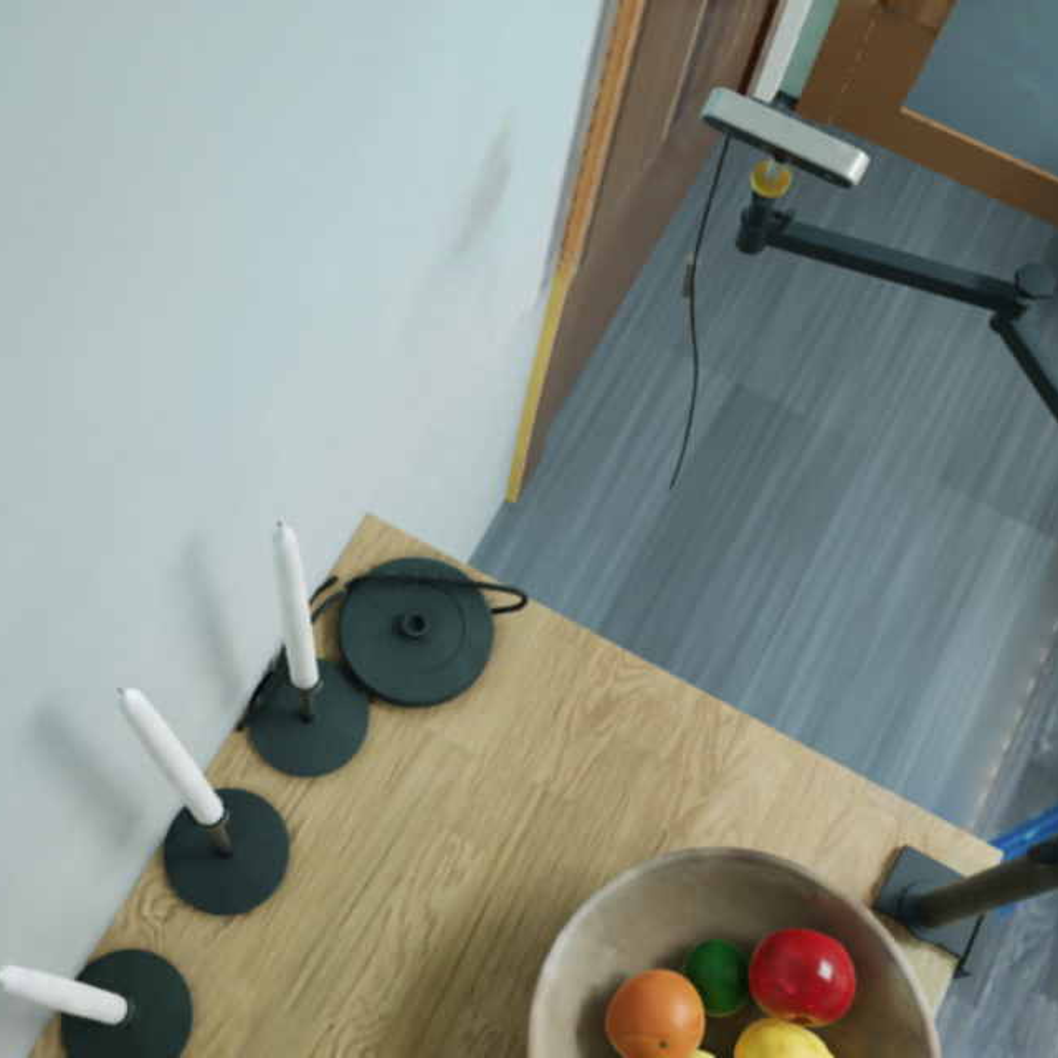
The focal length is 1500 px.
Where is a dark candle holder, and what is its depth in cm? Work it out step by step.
Pixel: (300, 733)
Endpoints: (281, 771), (347, 670)
Apparent size = √((347 − 281)² + (771 − 670)²) = 121 px
Physical size ≈ 11.0 cm
Depth = focal length × physical size ÷ apparent size = 1500 × 11.0 ÷ 121 = 136.4 cm
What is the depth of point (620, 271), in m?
2.26
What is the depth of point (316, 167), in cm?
85.3
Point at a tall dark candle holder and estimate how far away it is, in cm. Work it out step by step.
Pixel: (250, 847)
Endpoints: (163, 852), (290, 852)
Apparent size = 290 − 163 = 127 px
Physical size ≈ 11.1 cm
Depth = focal length × physical size ÷ apparent size = 1500 × 11.1 ÷ 127 = 131.1 cm
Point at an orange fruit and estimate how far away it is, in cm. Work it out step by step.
Pixel: (648, 1014)
Endpoints: (606, 1014), (704, 1014)
Apparent size = 704 − 606 = 98 px
Physical size ≈ 7.7 cm
Depth = focal length × physical size ÷ apparent size = 1500 × 7.7 ÷ 98 = 117.9 cm
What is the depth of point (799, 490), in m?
2.36
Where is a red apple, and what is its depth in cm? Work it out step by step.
Pixel: (791, 966)
Endpoints: (748, 977), (854, 977)
Apparent size = 854 − 748 = 106 px
Physical size ≈ 8.1 cm
Depth = focal length × physical size ÷ apparent size = 1500 × 8.1 ÷ 106 = 114.6 cm
